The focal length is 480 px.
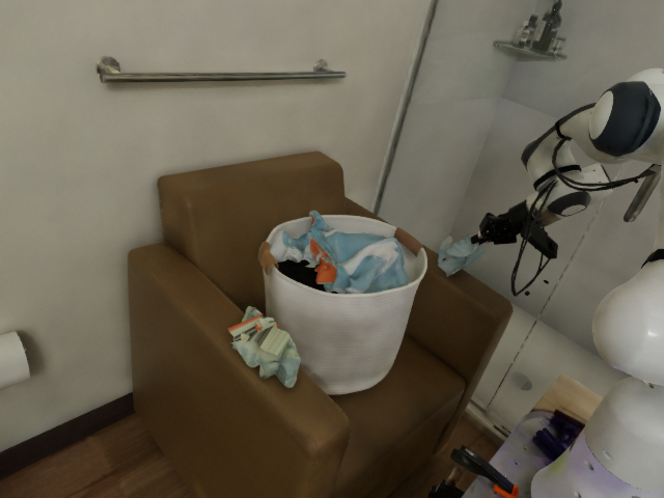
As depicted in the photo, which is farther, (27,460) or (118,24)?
(27,460)

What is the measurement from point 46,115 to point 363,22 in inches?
36.02

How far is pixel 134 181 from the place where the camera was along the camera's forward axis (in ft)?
3.865

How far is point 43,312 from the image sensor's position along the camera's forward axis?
3.888ft

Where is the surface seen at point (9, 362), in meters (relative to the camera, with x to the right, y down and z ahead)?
(-0.707, 0.249, 1.062)

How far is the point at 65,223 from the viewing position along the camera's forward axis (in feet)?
3.644

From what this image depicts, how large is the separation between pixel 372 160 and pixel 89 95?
1058mm

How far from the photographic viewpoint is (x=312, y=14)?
129.8 centimetres

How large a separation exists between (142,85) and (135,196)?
27.4cm

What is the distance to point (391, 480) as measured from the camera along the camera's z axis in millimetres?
1357

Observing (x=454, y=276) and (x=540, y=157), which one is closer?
(x=540, y=157)

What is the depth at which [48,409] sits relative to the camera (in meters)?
1.347

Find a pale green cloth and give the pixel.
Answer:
(257,331)

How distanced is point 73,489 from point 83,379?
0.307 meters

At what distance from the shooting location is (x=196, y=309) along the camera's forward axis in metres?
1.049

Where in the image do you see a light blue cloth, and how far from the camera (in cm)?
(459, 252), 129.8 cm

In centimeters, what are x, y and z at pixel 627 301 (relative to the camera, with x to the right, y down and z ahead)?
(31.3, 5.6, 51.3)

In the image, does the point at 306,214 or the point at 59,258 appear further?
the point at 306,214

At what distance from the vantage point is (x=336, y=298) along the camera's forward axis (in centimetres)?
101.1
